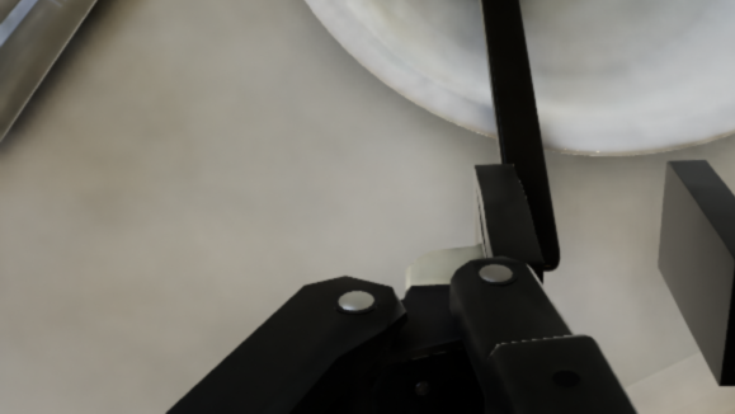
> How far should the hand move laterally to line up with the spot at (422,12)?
Left by 28 mm
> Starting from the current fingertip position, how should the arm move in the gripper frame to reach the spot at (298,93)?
Left by 55 mm, up by 5 mm, forward by 54 mm
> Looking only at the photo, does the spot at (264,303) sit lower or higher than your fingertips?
Lower
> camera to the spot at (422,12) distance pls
About 220 mm
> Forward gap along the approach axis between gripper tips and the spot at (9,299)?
About 24 mm
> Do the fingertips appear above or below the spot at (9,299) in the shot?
Above
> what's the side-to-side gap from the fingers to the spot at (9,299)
Left by 115 mm
